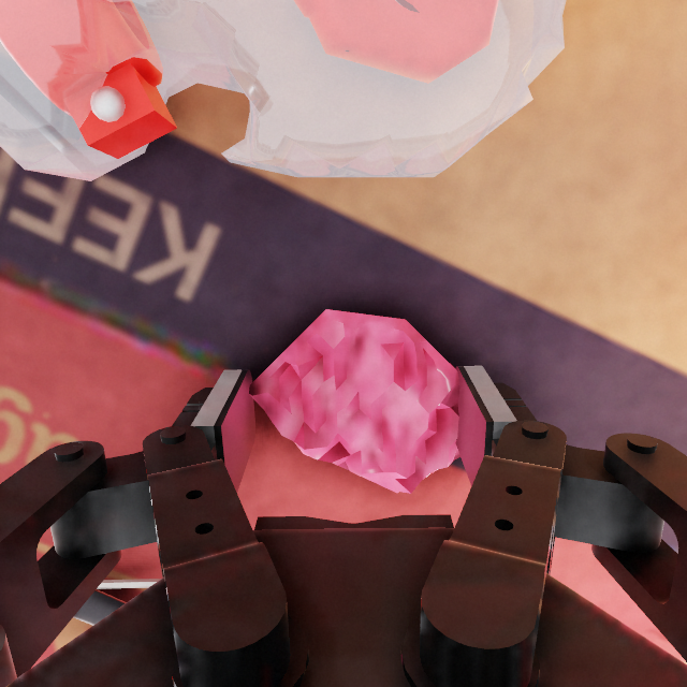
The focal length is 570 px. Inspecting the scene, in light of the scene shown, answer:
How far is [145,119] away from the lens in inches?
4.37

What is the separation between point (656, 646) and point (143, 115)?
11.7 cm

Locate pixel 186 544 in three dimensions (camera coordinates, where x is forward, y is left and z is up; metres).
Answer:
(0.074, 0.021, -0.026)

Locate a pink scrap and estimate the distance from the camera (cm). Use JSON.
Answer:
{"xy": [353, 406], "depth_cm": 14.9}

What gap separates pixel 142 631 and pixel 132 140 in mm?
94

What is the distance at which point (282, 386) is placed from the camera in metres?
0.149

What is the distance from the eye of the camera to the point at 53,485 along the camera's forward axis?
98mm

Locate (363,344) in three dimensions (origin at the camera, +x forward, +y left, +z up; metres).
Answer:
(0.147, -0.005, 0.000)

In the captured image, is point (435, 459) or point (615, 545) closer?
point (615, 545)

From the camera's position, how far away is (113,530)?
109 mm

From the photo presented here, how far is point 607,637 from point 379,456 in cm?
9.1

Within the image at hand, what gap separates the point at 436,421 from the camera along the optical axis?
0.513ft

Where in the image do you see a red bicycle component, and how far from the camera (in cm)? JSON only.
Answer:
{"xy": [134, 105], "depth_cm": 10.9}

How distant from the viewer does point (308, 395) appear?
14.8cm

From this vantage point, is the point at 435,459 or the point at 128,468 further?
the point at 435,459

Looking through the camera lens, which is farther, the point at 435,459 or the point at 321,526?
the point at 435,459

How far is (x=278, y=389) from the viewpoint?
0.495ft

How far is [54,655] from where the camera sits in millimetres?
66

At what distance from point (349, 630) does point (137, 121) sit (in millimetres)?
97
